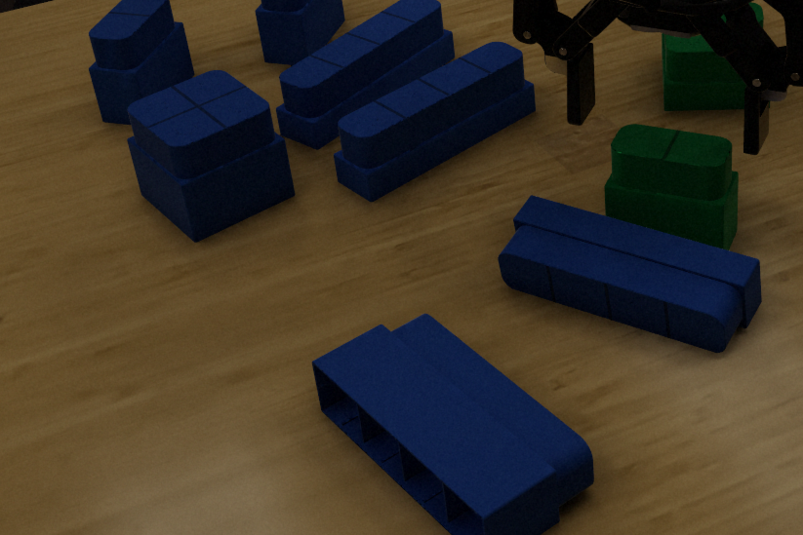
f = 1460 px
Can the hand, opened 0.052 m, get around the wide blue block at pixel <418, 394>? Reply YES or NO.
NO.
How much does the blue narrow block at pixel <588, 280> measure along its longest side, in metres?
Around 0.126 m.
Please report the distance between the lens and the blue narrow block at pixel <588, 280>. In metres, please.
Around 0.700 m.
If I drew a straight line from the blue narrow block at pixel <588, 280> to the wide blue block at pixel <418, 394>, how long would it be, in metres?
Around 0.111 m.
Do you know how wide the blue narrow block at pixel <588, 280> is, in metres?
Around 0.048 m.
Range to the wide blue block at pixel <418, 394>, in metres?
Around 0.629 m.
